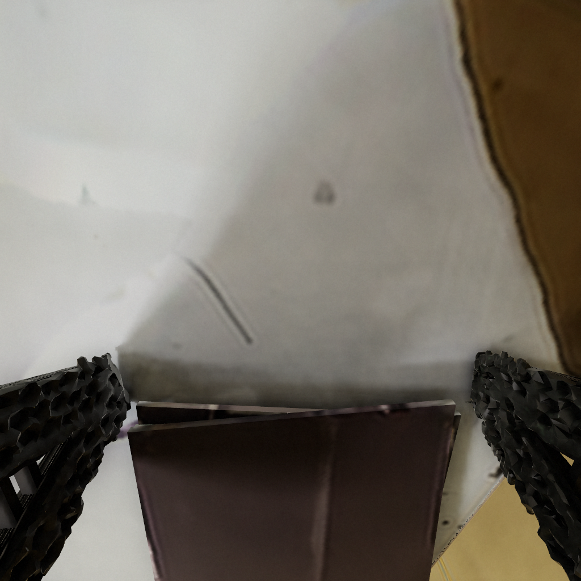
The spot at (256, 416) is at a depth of three inches.
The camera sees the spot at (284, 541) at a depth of three inches.
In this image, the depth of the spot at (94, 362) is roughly three inches.
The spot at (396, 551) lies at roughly three inches from the camera.
